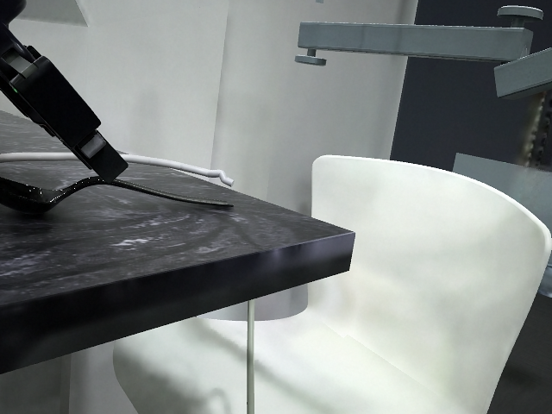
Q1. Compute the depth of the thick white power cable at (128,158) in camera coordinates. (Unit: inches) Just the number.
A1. 22.4

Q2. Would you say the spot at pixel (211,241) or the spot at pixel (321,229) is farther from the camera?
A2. spot at pixel (321,229)

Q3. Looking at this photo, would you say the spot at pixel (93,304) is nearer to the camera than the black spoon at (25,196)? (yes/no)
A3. Yes

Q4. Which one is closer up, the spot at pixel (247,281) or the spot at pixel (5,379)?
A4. spot at pixel (247,281)

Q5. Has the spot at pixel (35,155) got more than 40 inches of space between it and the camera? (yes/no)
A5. No

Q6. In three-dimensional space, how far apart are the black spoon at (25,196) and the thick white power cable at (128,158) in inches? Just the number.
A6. 5.8

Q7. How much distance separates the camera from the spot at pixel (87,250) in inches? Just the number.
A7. 14.0

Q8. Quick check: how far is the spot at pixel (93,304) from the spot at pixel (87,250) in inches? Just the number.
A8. 2.4

